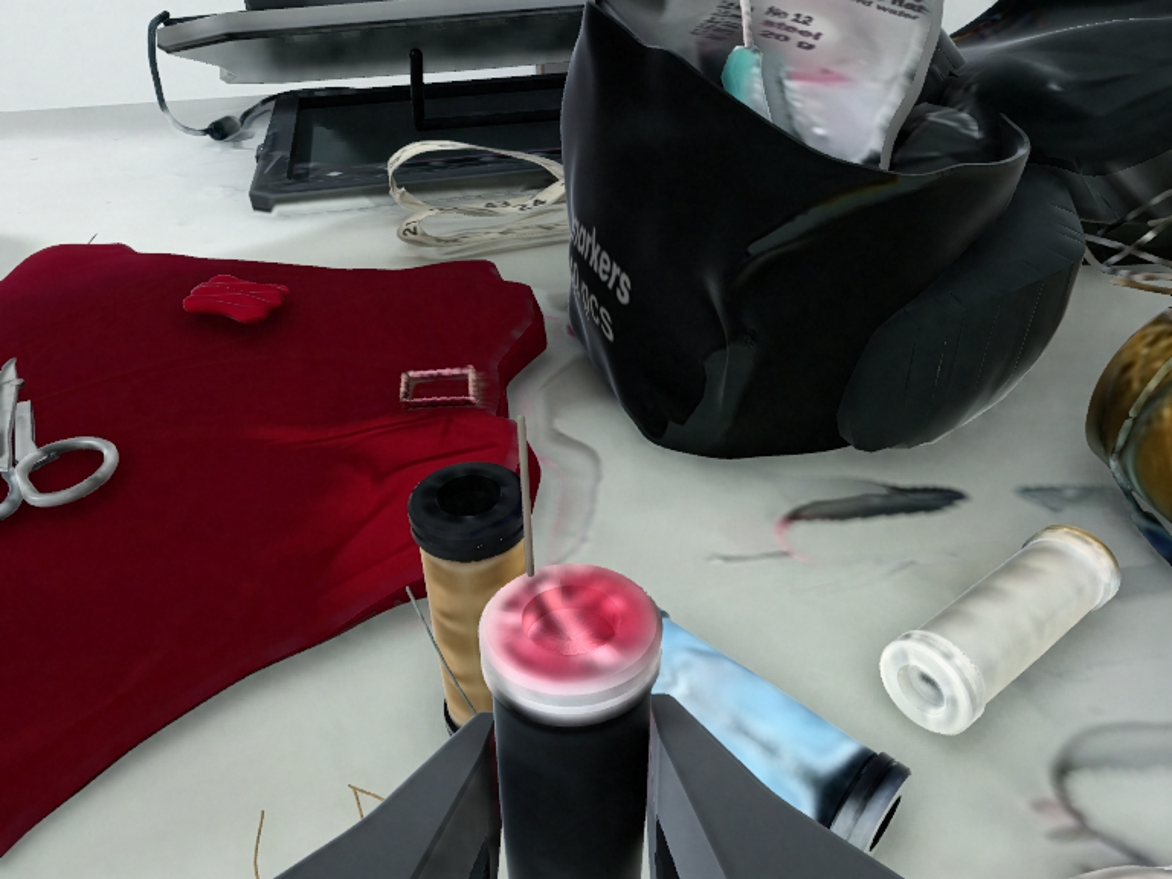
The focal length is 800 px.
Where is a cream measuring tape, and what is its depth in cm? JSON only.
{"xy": [415, 237], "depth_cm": 35.2}
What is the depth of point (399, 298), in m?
0.280
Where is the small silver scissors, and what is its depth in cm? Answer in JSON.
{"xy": [17, 487], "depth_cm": 20.0}
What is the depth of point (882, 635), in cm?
17.6
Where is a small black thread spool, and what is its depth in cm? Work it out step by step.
Position in the image: (574, 791)
Opposite edges: (481, 647), (661, 647)
Size in the image = 661 - 481 = 180 px
Actual size ~ 1.8 cm
Depth = focal length * actual size / size in the image = 800 * 1.8 / 180 = 8.0 cm
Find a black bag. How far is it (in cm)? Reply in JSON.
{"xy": [954, 370], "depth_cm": 19.6}
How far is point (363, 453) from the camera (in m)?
0.212
